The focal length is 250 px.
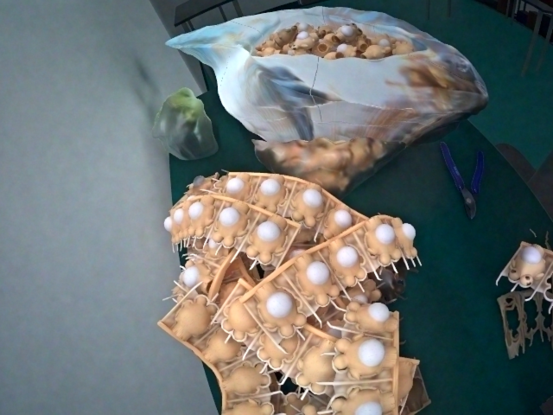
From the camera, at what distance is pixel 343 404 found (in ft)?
0.428

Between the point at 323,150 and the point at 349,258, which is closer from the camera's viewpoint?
the point at 349,258

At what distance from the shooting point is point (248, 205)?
0.242 m

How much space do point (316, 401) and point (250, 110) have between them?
0.321 m

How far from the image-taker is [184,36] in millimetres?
368

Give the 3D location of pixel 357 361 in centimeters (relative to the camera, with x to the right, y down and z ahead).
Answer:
(5.5, 10.5, 14.1)

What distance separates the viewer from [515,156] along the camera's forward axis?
1.762 feet

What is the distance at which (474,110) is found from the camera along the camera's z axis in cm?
19.5

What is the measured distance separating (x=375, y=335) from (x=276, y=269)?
9.7cm

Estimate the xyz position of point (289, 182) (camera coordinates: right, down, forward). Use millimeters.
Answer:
(13, -26, 261)

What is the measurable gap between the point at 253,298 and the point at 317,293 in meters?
0.052

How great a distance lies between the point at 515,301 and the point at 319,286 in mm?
255

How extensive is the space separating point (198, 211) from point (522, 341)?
0.408 meters

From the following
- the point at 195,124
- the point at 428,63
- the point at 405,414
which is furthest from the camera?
the point at 195,124

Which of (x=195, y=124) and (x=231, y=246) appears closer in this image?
(x=231, y=246)

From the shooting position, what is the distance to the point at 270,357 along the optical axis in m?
0.185

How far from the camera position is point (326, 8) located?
377 millimetres

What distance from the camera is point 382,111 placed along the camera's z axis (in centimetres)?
22.7

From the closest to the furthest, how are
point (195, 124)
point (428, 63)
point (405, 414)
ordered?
point (405, 414), point (428, 63), point (195, 124)

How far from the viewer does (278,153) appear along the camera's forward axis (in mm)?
330

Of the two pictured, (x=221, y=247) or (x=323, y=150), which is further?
(x=323, y=150)

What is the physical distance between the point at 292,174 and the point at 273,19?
0.346 meters

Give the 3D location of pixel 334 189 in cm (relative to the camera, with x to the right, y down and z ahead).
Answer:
(6.9, -2.1, 28.7)
